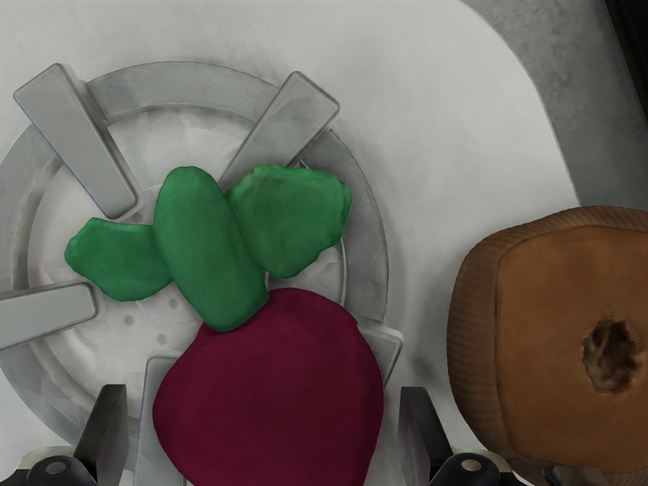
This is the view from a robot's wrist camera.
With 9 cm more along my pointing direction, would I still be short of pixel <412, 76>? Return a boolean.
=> false
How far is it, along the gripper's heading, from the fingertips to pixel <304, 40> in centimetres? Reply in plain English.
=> Moving straight along its axis, the tool tip reaches the level of pixel <304, 40> after 5.2 cm.
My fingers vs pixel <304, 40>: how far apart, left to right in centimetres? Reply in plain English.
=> The left/right displacement of pixel <304, 40> relative to the tool tip is 1.2 cm to the right.
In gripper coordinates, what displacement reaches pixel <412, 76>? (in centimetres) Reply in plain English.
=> In the end effector's own frame, reaching pixel <412, 76> takes a move of 4.6 cm to the right, 8.7 cm up and 4.6 cm forward.
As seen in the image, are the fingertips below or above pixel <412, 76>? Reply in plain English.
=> In the image, the fingertips are below pixel <412, 76>.
